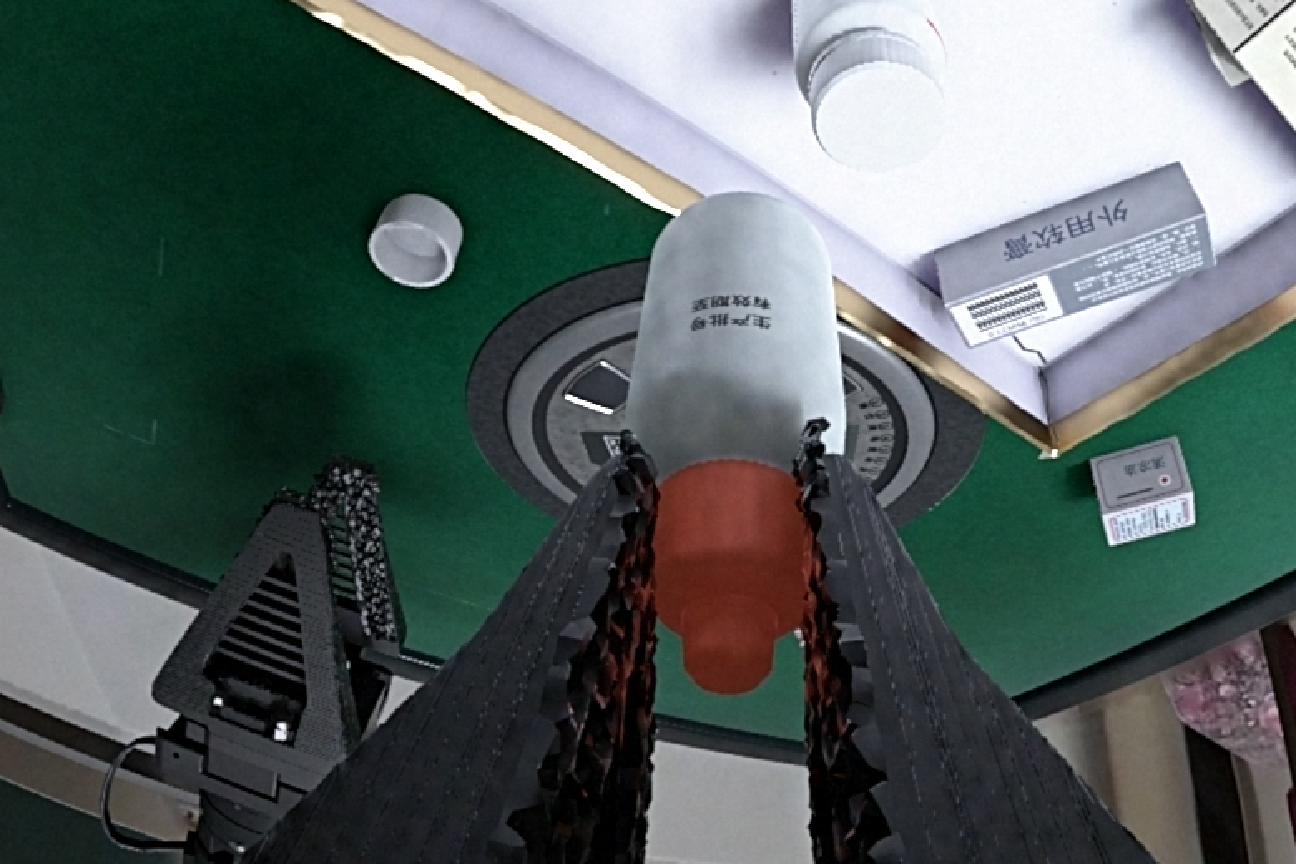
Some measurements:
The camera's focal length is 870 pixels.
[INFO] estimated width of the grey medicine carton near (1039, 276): 3.6 cm
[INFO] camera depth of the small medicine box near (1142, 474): 37.9 cm
